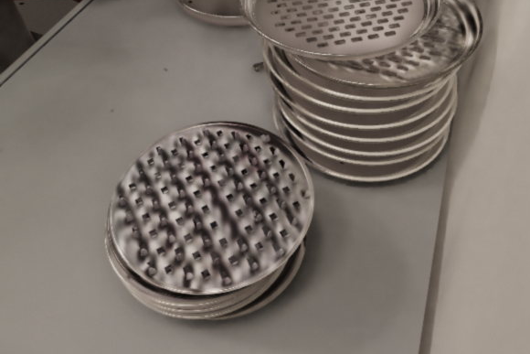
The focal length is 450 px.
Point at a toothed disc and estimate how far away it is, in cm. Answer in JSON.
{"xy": [227, 220], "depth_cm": 25.9}
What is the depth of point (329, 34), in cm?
32.4
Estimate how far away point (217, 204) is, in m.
0.266
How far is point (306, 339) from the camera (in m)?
0.282
